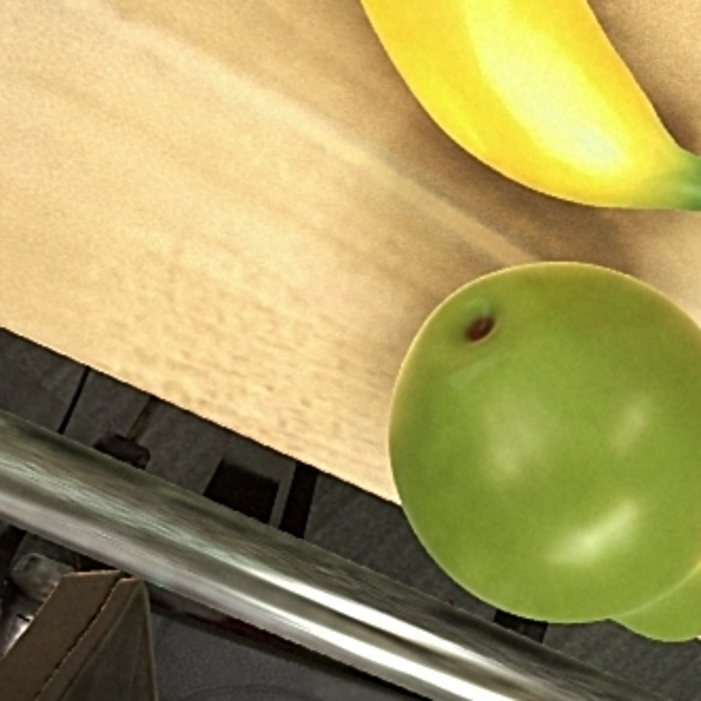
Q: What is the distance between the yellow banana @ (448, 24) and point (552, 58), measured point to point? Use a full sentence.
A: The 3D distance between the yellow banana @ (448, 24) and point (552, 58) comes to 0.7 in.
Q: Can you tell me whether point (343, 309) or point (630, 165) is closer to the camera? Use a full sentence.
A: Of point (343, 309) and point (630, 165), the camera is closer to point (630, 165).
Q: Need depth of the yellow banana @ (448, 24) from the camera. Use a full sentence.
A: Seen from the camera, the yellow banana @ (448, 24) lies at a depth of 5.6 in.
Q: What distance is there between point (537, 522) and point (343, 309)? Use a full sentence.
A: A straight line from point (537, 522) to point (343, 309) would be 2.9 in long.
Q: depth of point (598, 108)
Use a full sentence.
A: Seen from the camera, point (598, 108) lies at a depth of 5.8 in.
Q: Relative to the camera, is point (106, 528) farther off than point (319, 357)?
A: Yes
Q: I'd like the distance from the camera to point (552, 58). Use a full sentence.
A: The z-distance from the camera to point (552, 58) is 5.6 in.
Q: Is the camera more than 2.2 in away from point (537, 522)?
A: Yes
